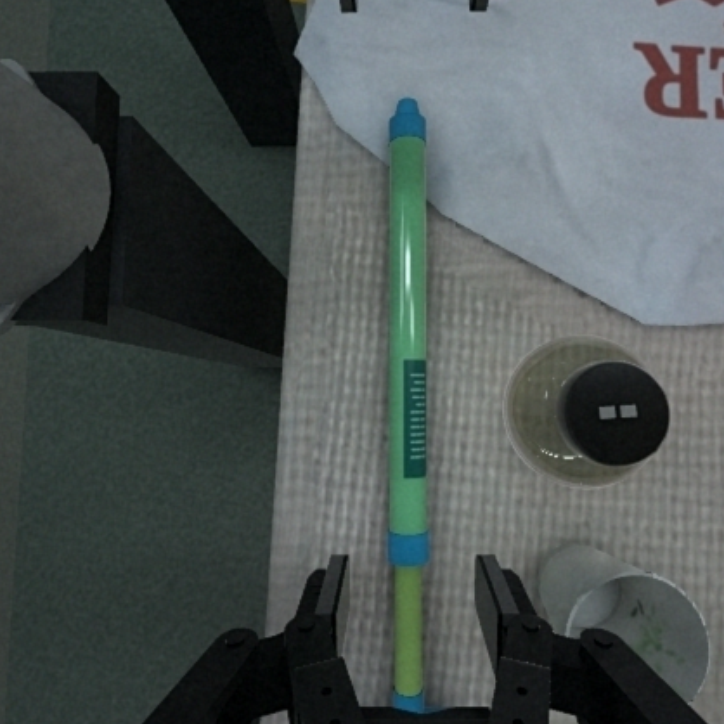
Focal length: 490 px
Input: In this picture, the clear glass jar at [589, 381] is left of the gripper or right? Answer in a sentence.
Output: The side of the gripper that the clear glass jar is on is the right.
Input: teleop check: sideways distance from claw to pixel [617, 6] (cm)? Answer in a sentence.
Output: For the fingers to line up with pixel [617, 6], the hand should shift 15.4 centimeters right.
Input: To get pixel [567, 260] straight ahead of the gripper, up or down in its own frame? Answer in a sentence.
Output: For pointing at pixel [567, 260], the required vertical shift in the gripper frame is up.
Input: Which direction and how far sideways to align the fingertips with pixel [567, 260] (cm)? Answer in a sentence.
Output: Measured left/right from the fingertips, pixel [567, 260] sits 11.2 centimeters right.
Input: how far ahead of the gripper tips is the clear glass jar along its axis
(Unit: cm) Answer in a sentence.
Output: For the fingertips to be even with the clear glass jar, the arm must advance 8.3 centimeters.
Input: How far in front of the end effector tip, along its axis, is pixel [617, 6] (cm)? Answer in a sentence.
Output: Measured along the approach axis, the fingertips are short of pixel [617, 6] by 20.8 centimeters.
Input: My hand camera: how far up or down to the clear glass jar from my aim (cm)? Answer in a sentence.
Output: To line the gripper up with the clear glass jar in its own frame, it must move 6.1 centimeters up.
